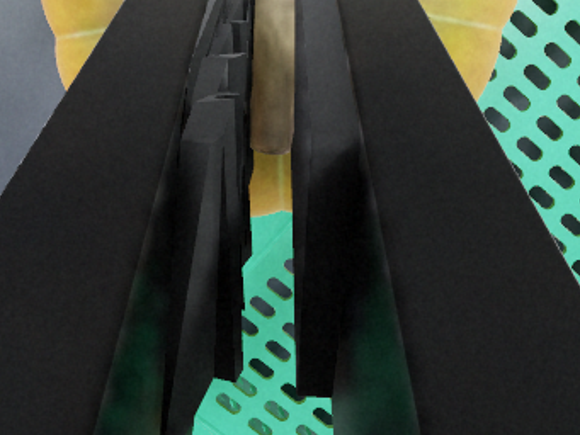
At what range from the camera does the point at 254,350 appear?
18.1 centimetres

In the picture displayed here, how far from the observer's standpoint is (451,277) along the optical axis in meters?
0.028

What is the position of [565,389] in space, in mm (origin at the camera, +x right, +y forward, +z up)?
(10, 25, -6)

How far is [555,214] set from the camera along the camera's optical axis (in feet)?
0.560

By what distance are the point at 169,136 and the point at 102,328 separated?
14mm

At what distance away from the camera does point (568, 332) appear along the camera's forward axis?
2.6cm

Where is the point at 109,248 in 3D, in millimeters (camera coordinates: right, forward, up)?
(-8, 29, -1)

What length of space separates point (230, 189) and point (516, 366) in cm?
2.3

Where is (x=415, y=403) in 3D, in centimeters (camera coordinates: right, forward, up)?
(0.5, 2.4, -0.7)

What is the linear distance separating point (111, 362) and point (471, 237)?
0.017 m

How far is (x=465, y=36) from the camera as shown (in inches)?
3.51

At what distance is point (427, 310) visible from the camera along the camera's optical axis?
27 mm

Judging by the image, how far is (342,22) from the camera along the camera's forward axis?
0.160 feet

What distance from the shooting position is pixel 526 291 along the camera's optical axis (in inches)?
1.10

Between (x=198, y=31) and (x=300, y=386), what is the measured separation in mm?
30

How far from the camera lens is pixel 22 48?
0.247 m

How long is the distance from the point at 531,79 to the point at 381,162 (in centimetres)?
25.2
